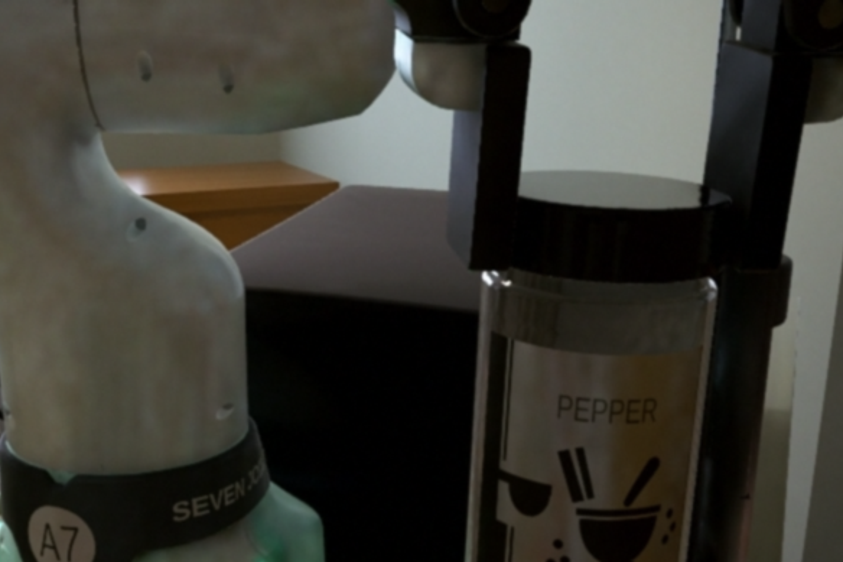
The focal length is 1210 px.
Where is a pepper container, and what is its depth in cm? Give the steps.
Position in the image: (543, 473)
Opposite edges: (470, 469), (695, 482)
Apparent size = sqrt((695 - 470)**2 + (482 - 469)**2) = 225 px
True size ~ 4.2 cm
Depth = focal length * true size / apparent size = 1210 * 4.2 / 225 = 22.6 cm
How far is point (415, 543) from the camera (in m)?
0.809
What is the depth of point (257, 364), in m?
0.801
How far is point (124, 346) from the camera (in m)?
0.494
